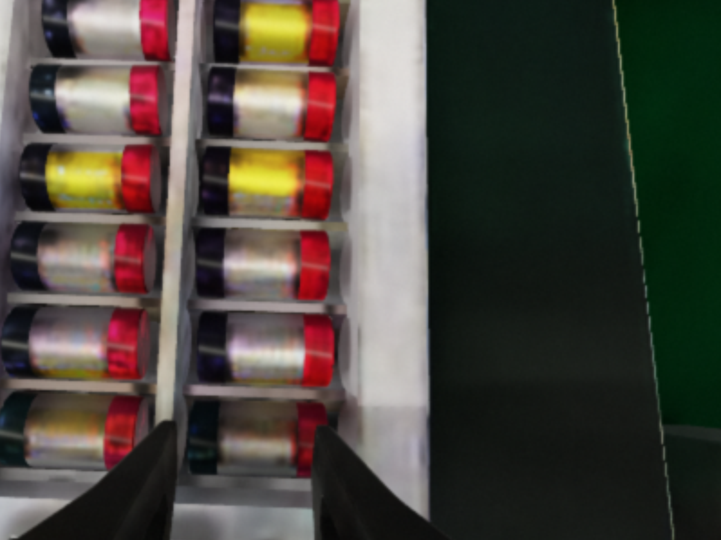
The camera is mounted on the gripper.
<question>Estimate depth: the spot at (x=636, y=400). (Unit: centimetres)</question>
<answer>17.1 cm</answer>
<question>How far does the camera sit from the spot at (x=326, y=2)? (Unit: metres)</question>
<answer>0.150 m</answer>
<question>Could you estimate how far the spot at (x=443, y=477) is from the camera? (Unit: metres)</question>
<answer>0.156 m</answer>
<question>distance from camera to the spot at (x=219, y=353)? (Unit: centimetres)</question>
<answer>12.8 cm</answer>
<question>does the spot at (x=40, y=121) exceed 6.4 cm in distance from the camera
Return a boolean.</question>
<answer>true</answer>
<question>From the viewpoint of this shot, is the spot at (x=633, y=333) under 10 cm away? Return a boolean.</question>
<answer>false</answer>
